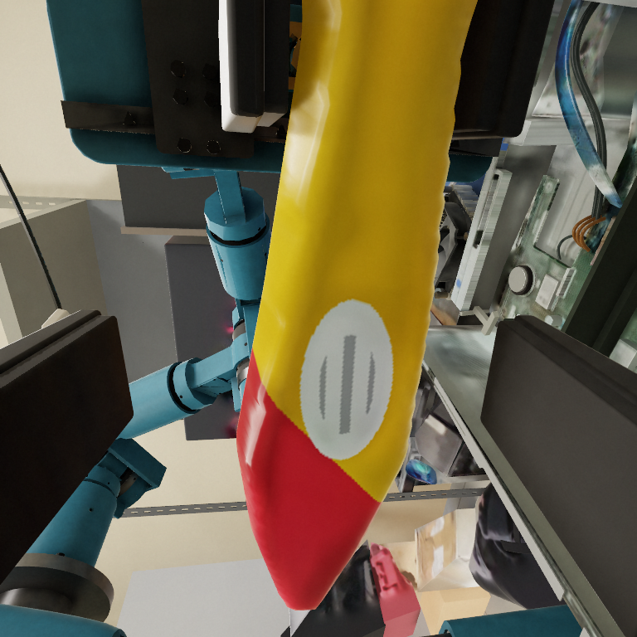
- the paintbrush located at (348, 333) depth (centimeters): 6.1
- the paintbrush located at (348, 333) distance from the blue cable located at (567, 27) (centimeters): 23.4
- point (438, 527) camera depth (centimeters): 154.2
